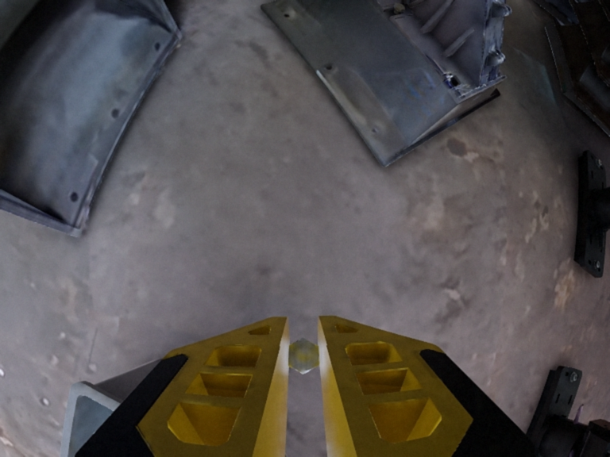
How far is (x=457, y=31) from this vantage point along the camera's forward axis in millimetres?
221

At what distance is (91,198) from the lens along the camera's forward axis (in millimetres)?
239

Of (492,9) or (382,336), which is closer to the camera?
(382,336)

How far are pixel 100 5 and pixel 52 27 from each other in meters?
0.058

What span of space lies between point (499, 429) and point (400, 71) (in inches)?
11.94

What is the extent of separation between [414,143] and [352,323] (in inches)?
10.39

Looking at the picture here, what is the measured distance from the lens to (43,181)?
198mm

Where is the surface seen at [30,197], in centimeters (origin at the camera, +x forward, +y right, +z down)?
(19.2, -23.0, -2.6)

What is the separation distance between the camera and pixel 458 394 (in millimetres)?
45

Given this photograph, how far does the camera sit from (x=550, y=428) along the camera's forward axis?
25.8cm

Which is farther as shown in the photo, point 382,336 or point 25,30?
point 25,30

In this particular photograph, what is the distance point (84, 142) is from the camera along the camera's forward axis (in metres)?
0.218

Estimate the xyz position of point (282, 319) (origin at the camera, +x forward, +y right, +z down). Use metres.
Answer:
(0.085, -0.006, 0.025)

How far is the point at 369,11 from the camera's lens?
256mm

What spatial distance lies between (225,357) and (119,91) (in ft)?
0.902

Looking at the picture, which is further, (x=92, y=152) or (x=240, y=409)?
(x=92, y=152)

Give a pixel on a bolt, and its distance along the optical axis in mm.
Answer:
[306, 358], 90 mm

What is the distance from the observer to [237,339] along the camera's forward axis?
7.2 cm
